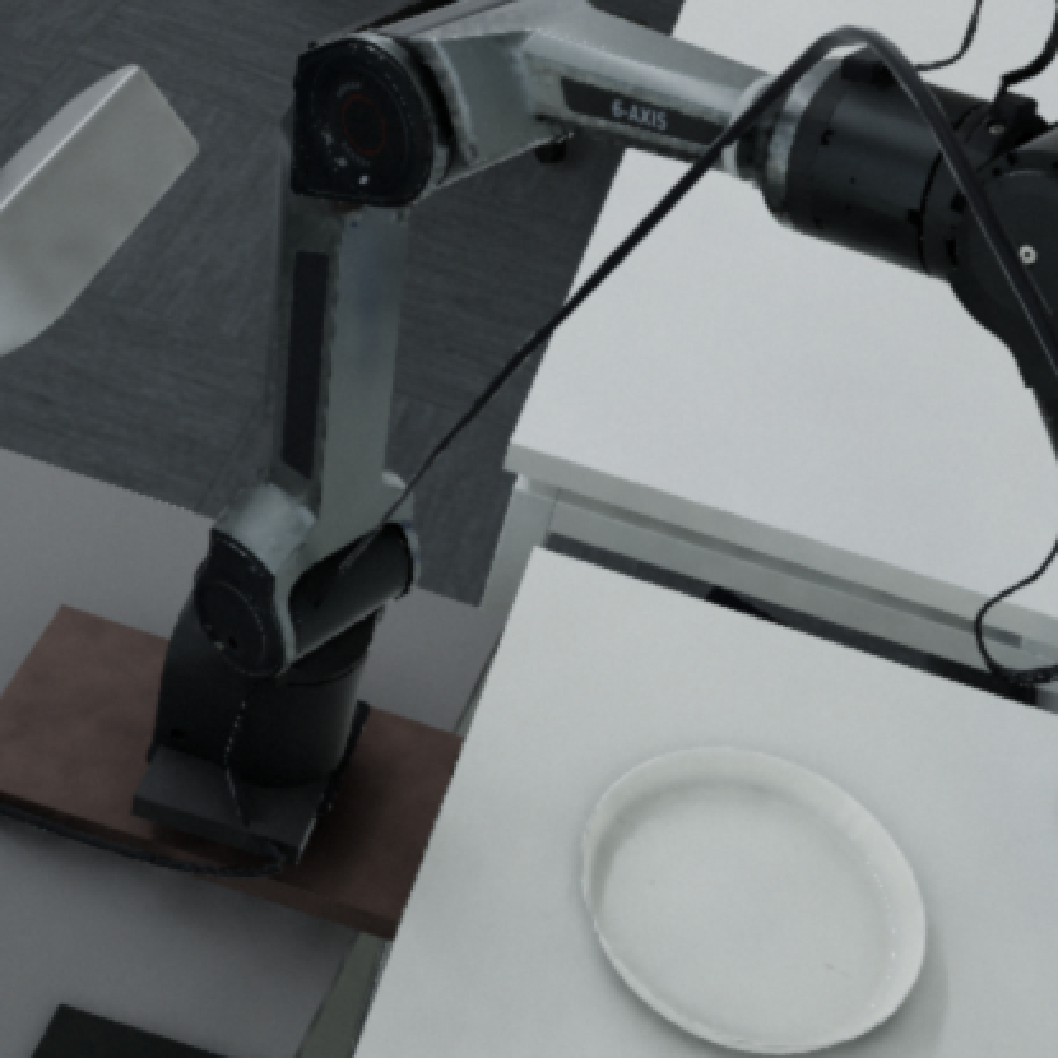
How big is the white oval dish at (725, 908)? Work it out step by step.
Physical size ~ 18.3 cm
Opposite edges: (626, 775), (876, 1025)
Apparent size = sqrt((876 - 626)**2 + (1025 - 775)**2) = 354 px
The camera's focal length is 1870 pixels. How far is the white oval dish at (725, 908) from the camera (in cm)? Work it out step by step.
Distance = focal length * physical size / apparent size = 1870 * 18.3 / 354 = 96.7 cm
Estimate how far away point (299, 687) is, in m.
0.89
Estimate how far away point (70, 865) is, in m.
0.93
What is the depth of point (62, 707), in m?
0.98
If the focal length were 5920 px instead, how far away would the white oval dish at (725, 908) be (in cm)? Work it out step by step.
Distance = focal length * physical size / apparent size = 5920 * 18.3 / 354 = 306.0 cm
